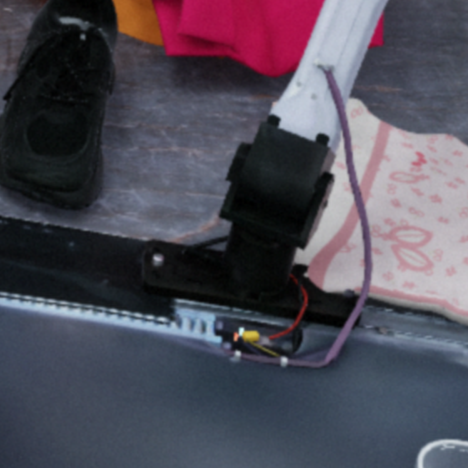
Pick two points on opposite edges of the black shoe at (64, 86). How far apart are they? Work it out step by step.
Real size ~ 9.1 cm
Opposite edges: (15, 80), (111, 92)
Apparent size = sqrt((111 - 15)**2 + (92 - 80)**2) = 97 px
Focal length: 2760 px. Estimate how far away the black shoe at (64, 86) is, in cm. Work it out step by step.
Distance = focal length * real size / apparent size = 2760 * 9.1 / 97 = 258.9 cm
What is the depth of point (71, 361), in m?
2.358
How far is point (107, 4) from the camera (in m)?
2.663
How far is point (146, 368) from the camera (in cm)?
237.3
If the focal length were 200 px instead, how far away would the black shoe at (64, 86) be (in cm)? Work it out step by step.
Distance = focal length * real size / apparent size = 200 * 9.1 / 97 = 18.8 cm
